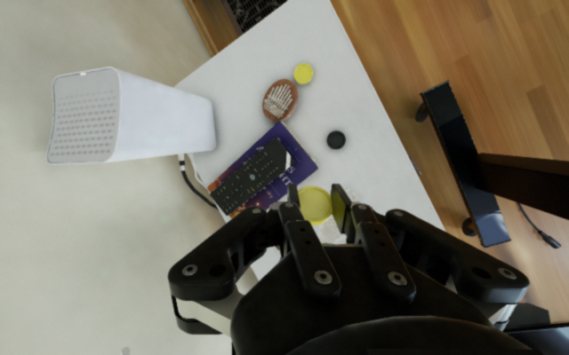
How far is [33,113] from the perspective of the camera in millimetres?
273

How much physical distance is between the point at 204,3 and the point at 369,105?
1069mm

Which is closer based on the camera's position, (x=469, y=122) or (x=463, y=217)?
(x=469, y=122)

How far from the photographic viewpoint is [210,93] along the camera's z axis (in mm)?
410

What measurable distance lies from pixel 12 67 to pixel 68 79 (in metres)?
0.113

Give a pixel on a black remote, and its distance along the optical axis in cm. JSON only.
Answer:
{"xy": [228, 197], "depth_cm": 37.9}

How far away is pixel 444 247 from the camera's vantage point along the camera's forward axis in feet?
0.324

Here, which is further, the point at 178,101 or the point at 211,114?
the point at 211,114

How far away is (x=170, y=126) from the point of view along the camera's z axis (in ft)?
0.972

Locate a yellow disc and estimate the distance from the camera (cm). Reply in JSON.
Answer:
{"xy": [300, 71], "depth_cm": 36.5}

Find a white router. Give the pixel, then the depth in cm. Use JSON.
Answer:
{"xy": [140, 119], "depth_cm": 24.9}

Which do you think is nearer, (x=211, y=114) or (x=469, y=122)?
(x=211, y=114)

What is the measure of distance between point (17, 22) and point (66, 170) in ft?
0.755

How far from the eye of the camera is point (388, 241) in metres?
0.092

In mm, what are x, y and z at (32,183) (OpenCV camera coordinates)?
(-281, 6, 243)

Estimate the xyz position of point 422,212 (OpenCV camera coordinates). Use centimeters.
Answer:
(23.6, 6.0, 37.1)

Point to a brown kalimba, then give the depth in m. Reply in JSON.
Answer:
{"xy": [284, 92], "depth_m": 0.360}

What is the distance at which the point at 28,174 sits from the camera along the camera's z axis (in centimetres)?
24.3

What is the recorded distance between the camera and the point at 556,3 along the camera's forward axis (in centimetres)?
76.3

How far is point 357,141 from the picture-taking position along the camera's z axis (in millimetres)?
372

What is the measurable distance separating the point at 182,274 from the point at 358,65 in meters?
0.383
